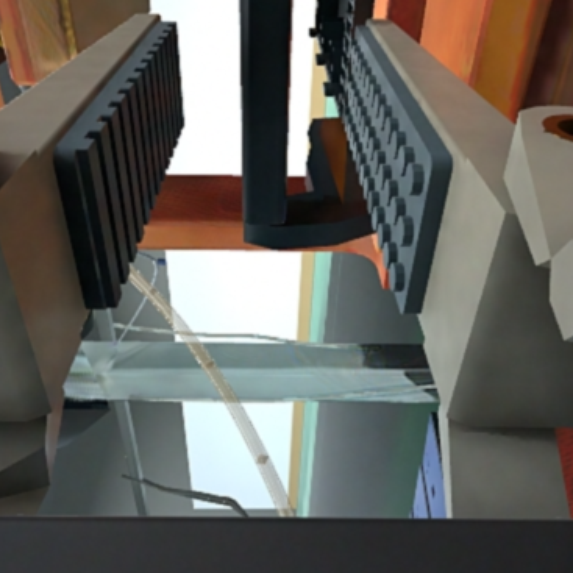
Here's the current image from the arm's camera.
(1) So is the surface at (263, 224) further from the camera than 7 inches, would you say?
Solution: No
(2) Which is closest to the camera between the surface at (91, 323) and the surface at (475, 217)?
Solution: The surface at (475, 217)
(3) So how far away from us is the surface at (456, 94) in this picture? [inches]
Solution: Around 2 inches
